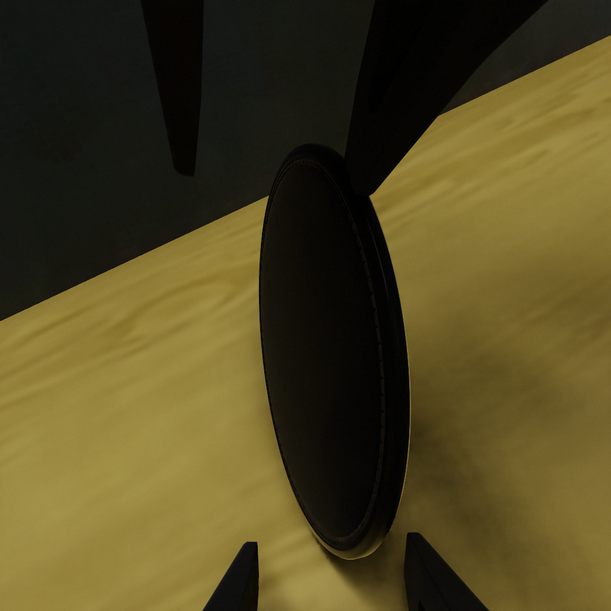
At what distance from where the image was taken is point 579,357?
0.186 m

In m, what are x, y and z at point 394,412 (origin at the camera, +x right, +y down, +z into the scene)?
(0.016, 0.020, 0.089)

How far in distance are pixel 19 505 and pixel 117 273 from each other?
14.6 centimetres

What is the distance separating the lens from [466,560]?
0.465 ft

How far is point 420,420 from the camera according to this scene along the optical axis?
179mm

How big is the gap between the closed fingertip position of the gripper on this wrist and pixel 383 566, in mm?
33

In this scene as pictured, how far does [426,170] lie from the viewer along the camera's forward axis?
31.4cm

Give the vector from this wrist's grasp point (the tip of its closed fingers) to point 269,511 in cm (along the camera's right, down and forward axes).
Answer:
(-1.9, 0.7, 4.3)

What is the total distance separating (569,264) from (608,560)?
0.133 meters

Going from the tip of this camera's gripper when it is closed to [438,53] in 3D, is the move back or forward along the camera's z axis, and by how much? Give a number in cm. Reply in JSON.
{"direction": "back", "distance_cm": 5.1}

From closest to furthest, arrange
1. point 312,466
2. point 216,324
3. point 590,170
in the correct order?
point 312,466, point 216,324, point 590,170

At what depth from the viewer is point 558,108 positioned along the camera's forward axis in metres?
0.343

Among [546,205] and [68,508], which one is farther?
[546,205]

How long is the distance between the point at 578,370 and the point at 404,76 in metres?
0.148

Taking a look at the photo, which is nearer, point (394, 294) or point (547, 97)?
point (394, 294)

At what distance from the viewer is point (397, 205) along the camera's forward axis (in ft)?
0.951

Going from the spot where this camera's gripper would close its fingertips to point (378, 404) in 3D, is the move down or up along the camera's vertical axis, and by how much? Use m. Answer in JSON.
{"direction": "up", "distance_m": 0.044}

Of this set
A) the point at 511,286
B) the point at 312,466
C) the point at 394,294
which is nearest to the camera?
the point at 394,294

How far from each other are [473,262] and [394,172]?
0.110m

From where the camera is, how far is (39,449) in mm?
204

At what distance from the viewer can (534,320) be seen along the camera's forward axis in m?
0.204

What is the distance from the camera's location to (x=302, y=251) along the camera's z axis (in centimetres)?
13.3

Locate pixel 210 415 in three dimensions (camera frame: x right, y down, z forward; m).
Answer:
(-0.040, 0.046, 0.200)

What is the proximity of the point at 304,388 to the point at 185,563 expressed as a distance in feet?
0.242

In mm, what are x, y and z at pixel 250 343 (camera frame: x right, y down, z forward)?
(-26, 18, 227)

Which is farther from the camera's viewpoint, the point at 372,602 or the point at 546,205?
the point at 546,205

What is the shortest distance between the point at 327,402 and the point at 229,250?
0.609 feet
